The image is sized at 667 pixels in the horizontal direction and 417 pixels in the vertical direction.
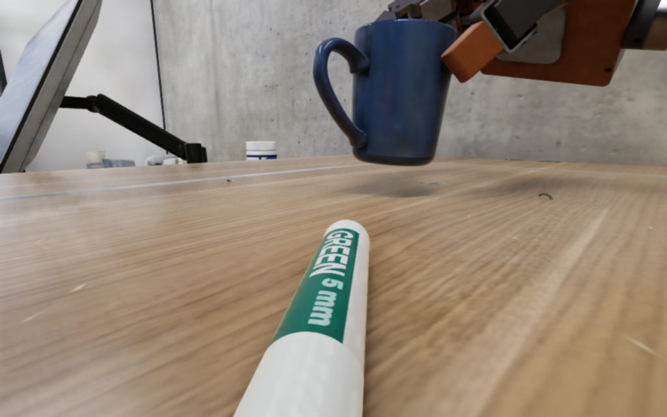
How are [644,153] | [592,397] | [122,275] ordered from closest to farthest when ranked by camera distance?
[592,397], [122,275], [644,153]

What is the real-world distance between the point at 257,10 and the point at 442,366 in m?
1.562

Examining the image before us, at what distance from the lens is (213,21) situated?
5.231 ft

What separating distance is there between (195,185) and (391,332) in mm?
310

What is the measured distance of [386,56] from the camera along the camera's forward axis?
0.781 feet

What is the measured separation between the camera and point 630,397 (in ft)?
0.208

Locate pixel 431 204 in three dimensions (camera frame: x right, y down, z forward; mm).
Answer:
(75, -3, 248)

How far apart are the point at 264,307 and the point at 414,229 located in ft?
0.350

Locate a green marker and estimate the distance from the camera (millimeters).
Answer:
[320, 322], 56 millimeters

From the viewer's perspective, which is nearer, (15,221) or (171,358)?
(171,358)

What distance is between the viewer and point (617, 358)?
0.075 m

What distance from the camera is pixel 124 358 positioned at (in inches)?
2.93

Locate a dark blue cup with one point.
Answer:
(388, 73)

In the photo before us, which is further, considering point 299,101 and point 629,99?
point 299,101

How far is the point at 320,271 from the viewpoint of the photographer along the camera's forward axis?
0.257 feet

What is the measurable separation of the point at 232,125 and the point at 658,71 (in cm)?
150.1

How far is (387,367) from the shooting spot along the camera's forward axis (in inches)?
2.82

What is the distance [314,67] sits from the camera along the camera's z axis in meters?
0.238

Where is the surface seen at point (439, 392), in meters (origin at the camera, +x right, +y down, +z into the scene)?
(0.021, 0.037, 0.065)
